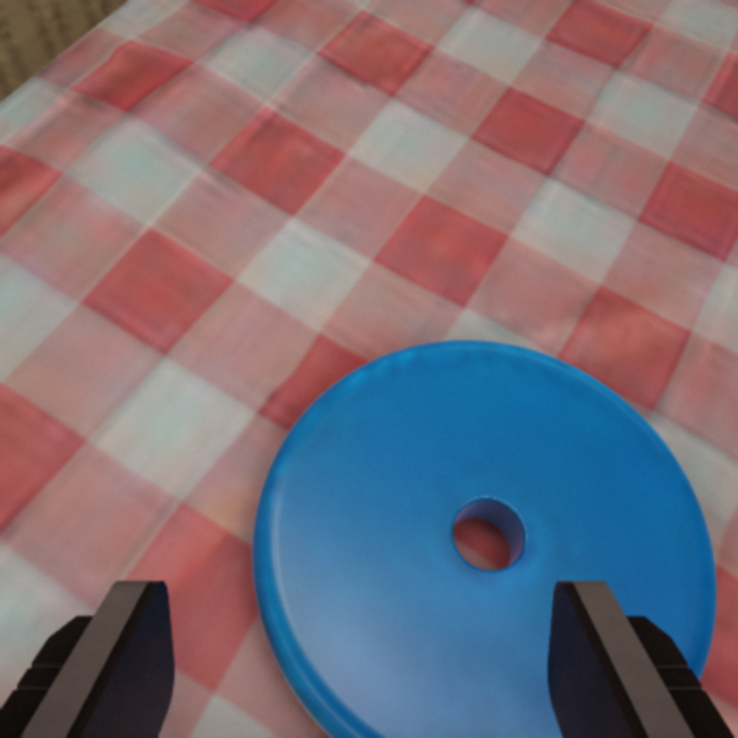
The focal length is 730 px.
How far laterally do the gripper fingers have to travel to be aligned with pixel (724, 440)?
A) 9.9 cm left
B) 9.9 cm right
B

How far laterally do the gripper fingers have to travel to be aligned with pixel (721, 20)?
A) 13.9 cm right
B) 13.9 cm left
A

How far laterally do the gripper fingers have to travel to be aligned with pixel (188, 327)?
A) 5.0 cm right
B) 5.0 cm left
B

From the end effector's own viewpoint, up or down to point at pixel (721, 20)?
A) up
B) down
A

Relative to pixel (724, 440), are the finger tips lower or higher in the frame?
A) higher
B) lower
B

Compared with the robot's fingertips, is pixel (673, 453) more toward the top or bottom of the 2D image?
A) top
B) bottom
A

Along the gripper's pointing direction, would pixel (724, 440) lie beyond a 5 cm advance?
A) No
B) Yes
B

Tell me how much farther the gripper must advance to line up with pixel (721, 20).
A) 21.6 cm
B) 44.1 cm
A

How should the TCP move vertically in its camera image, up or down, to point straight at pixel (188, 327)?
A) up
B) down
A

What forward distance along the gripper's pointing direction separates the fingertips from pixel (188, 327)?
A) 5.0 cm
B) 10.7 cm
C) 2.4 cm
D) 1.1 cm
B

